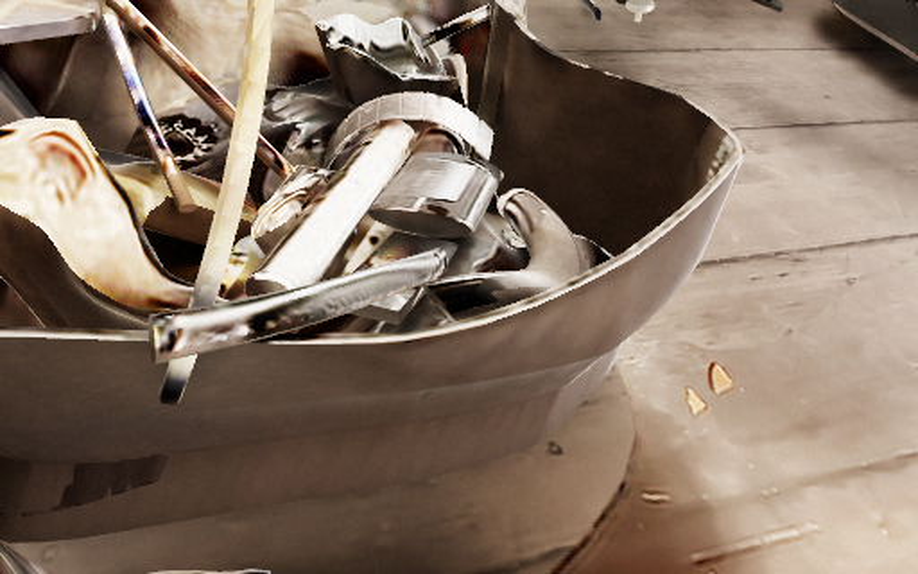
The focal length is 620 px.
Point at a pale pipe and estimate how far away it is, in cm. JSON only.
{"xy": [341, 216], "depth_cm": 27.6}
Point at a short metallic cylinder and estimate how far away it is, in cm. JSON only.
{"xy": [431, 180], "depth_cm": 31.2}
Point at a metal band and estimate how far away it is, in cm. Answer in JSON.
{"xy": [366, 117], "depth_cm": 35.2}
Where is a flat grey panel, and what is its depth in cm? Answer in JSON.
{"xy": [27, 15], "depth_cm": 27.3}
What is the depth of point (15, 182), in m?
0.222
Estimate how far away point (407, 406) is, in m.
0.264
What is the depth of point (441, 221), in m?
0.289
